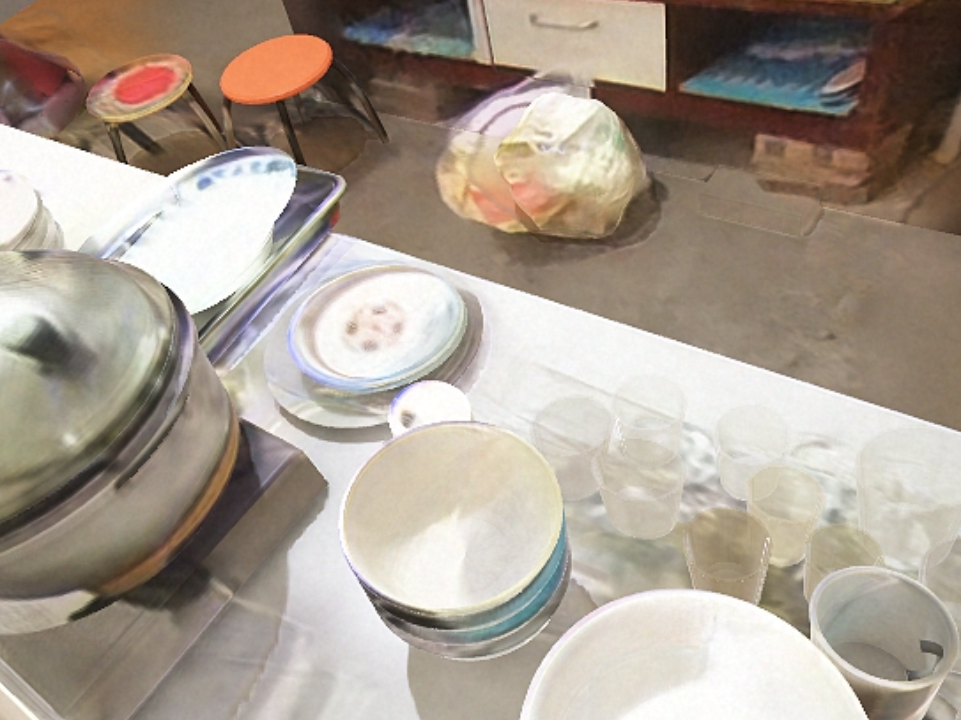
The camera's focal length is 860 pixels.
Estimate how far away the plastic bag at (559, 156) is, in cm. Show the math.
Physical span ≈ 31.8 cm
Opposite edges: (516, 125), (626, 206)
Span in the image = √((626 − 516)² + (206 − 125)²) = 137 px
Depth = focal length × physical span ÷ span in the image = 860 × 31.8 ÷ 137 = 199.6 cm
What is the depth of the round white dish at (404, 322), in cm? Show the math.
Physical span ≈ 18.3 cm
Opposite edges: (290, 354), (459, 298)
Span in the image = √((459 − 290)² + (354 − 298)²) = 178 px
Depth = focal length × physical span ÷ span in the image = 860 × 18.3 ÷ 178 = 88.4 cm
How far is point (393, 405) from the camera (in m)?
0.718
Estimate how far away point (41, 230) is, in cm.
102.3
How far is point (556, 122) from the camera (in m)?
1.912
